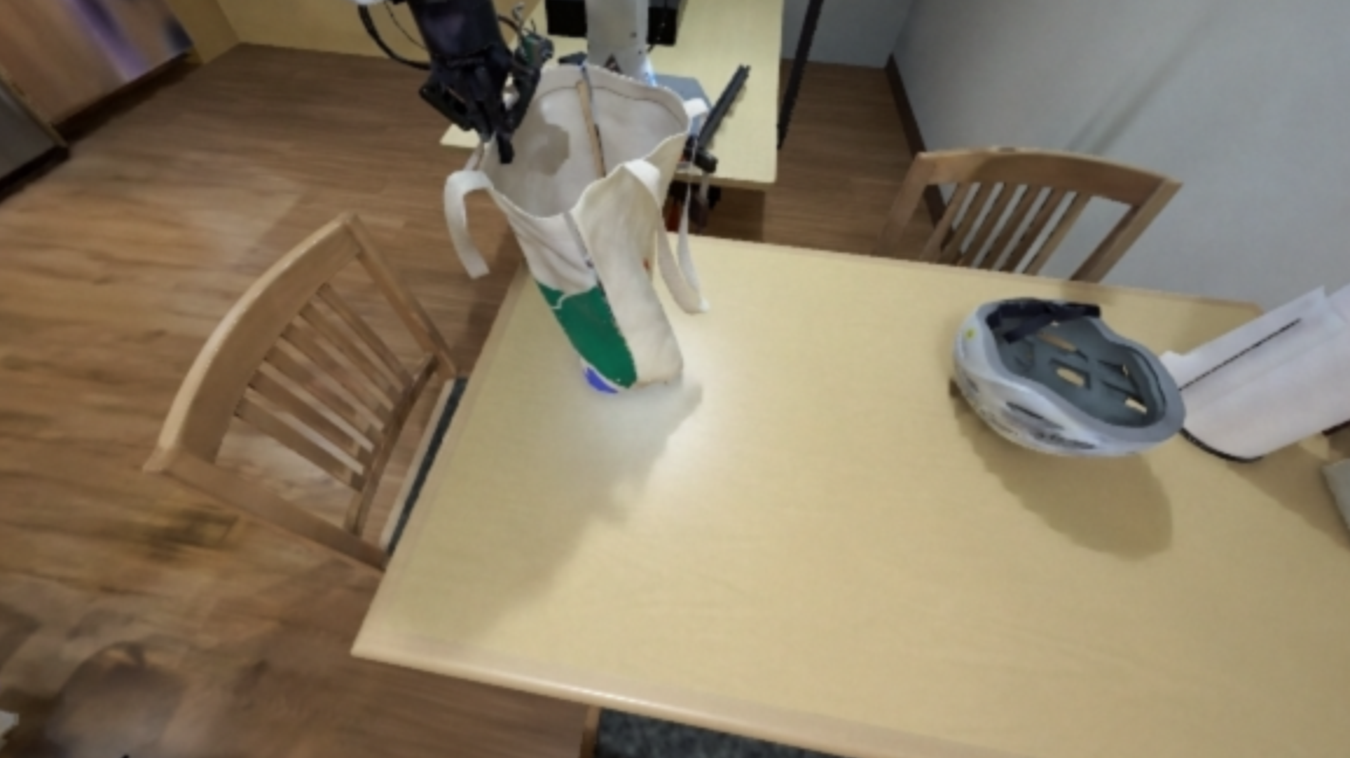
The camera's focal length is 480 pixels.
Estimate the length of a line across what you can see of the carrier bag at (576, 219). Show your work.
Physical span ≈ 37.4 cm
Edge pixels: (576, 65), (576, 353)
Apparent span = 353 - 65 = 288 px
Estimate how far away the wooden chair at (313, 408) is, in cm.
74.8
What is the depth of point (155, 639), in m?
1.176
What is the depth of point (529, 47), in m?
1.168
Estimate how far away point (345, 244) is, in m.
0.802
